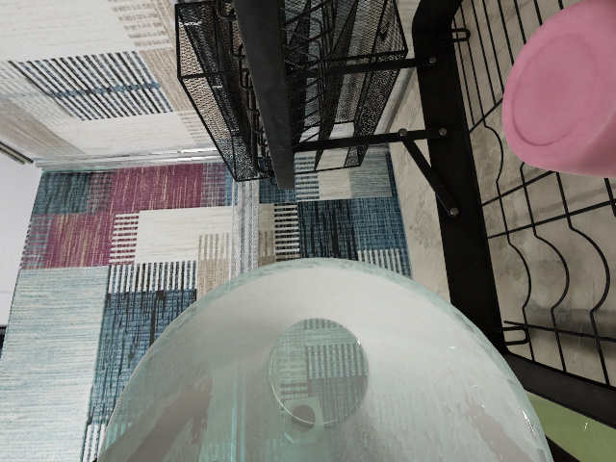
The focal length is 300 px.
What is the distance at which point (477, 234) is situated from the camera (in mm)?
330

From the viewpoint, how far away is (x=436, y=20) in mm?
372

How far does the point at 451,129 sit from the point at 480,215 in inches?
4.21

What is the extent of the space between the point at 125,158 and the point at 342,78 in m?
0.597

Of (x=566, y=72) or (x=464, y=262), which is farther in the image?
(x=464, y=262)

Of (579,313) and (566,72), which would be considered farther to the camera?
(579,313)

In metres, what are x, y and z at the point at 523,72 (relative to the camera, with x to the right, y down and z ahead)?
(0.093, -0.069, 0.129)

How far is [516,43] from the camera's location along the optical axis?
0.301m

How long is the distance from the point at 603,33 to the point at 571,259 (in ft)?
0.747

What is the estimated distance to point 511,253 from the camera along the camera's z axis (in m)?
0.331

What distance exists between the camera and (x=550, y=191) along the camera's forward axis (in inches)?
10.78

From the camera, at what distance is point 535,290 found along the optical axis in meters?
0.300

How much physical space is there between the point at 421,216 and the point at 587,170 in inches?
18.53

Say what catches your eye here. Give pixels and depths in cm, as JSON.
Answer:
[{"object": "black dish rack", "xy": [454, 172], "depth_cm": 34.3}, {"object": "black wire tiered shelf", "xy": [222, 60], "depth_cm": 42.6}]

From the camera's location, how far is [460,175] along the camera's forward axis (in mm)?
342

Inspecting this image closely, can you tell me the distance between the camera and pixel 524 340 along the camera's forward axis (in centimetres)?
30.9

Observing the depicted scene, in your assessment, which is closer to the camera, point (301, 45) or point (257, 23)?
point (257, 23)

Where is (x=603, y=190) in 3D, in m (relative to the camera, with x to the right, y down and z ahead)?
(0.224, -0.031, 0.225)
